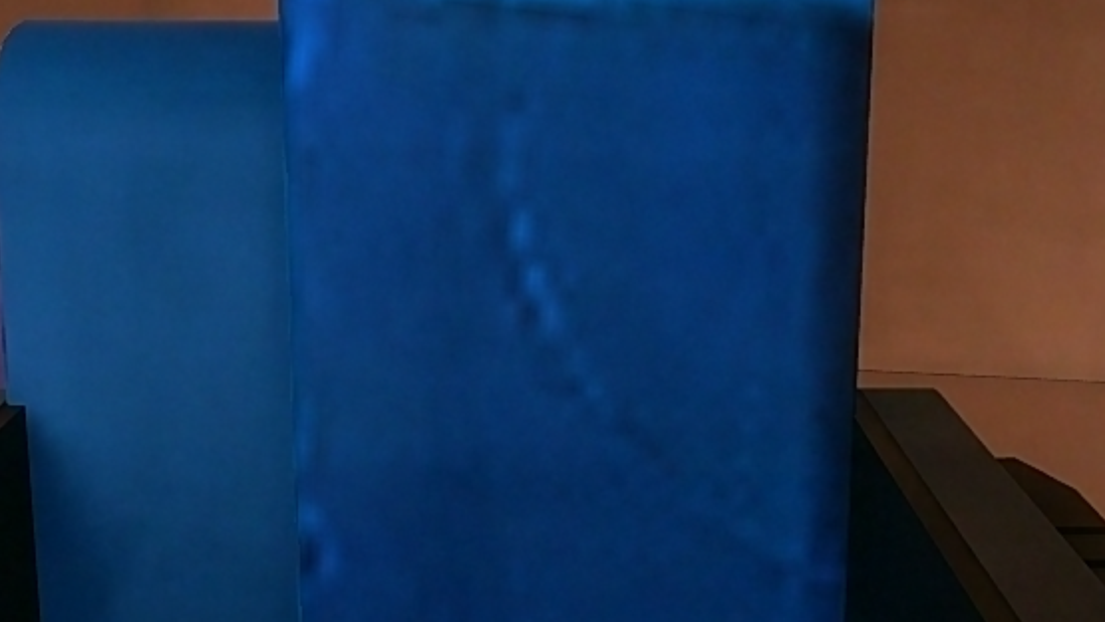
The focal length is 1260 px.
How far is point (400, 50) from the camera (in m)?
0.075
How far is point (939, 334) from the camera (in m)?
0.268
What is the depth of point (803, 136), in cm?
7.6
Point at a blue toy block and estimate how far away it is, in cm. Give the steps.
Pixel: (489, 311)
Edge pixels: (28, 452), (852, 452)
Size in the image = 852 − 28 = 824 px
True size ≈ 5.2 cm
Depth = focal length × true size ÷ size in the image = 1260 × 5.2 ÷ 824 = 8.0 cm
